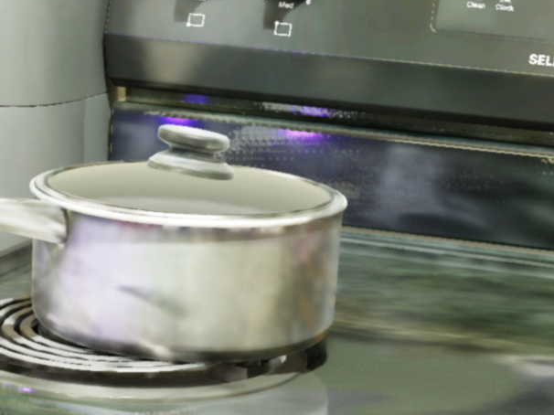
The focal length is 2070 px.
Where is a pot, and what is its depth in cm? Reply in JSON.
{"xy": [112, 293], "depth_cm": 120.6}
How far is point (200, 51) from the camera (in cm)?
164.8
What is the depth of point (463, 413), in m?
1.20
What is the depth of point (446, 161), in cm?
162.4
